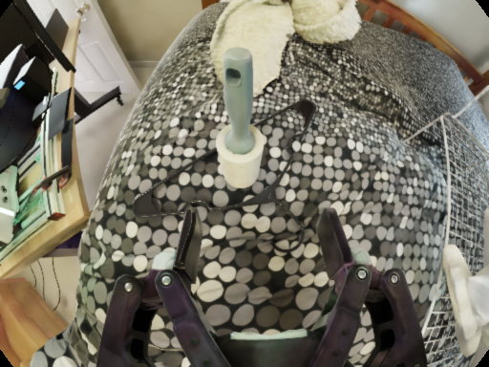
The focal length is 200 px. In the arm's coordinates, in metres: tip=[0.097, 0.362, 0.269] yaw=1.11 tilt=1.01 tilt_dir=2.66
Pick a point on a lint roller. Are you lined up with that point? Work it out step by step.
Lint roller: at (234, 139)
Where the gripper would land if lowered vertically: (245, 226)
Offset right in the image ~ -0.018 m
Offset up in the image ~ 0.094 m
Image right, in the arm's axes = (cos(yaw), sin(yaw)) = (cos(1.11), sin(1.11)) = (0.445, 0.896)
Image up, in the arm's axes = (-sin(yaw), cos(yaw)) = (-0.896, 0.445)
Move = offset right * image right + offset up * image up = -0.018 * (0.445, 0.896) + 0.094 * (-0.896, 0.445) = (-0.092, 0.026) m
Goal = tip + move = (0.097, 0.362) + (-0.092, 0.026) = (0.005, 0.388) m
Length of the move = sqrt((-0.092)**2 + 0.026**2) = 0.096 m
Lined up (within 0.02 m)? 0.096 >= 0.02, so no
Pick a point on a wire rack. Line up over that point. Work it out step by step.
Wire rack: at (447, 230)
Where the gripper would land if lowered vertically: (245, 226)
Offset right in the image ~ 0.329 m
Offset up in the image ~ -0.040 m
Image right, in the arm's axes = (cos(yaw), sin(yaw)) = (cos(1.11), sin(1.11)) = (0.445, 0.896)
Image up, in the arm's axes = (-sin(yaw), cos(yaw)) = (-0.896, 0.445)
Move = offset right * image right + offset up * image up = 0.329 * (0.445, 0.896) + (-0.040) * (-0.896, 0.445) = (0.182, 0.277) m
Goal = tip + move = (0.097, 0.362) + (0.182, 0.277) = (0.279, 0.639) m
Length of the move = sqrt(0.182**2 + 0.277**2) = 0.331 m
Lined up before moving (within 0.02 m)? 0.331 >= 0.02, so no
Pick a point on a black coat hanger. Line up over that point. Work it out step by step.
Black coat hanger: at (147, 209)
Where the gripper would land if lowered vertically: (245, 226)
Offset right in the image ~ -0.170 m
Offset up in the image ~ 0.022 m
Image right, in the arm's axes = (cos(yaw), sin(yaw)) = (cos(1.11), sin(1.11)) = (0.445, 0.896)
Image up, in the arm's axes = (-sin(yaw), cos(yaw)) = (-0.896, 0.445)
Move = offset right * image right + offset up * image up = -0.170 * (0.445, 0.896) + 0.022 * (-0.896, 0.445) = (-0.095, -0.143) m
Goal = tip + move = (0.097, 0.362) + (-0.095, -0.143) = (0.002, 0.219) m
Length of the move = sqrt((-0.095)**2 + (-0.143)**2) = 0.172 m
Lined up before moving (within 0.02 m)? 0.172 >= 0.02, so no
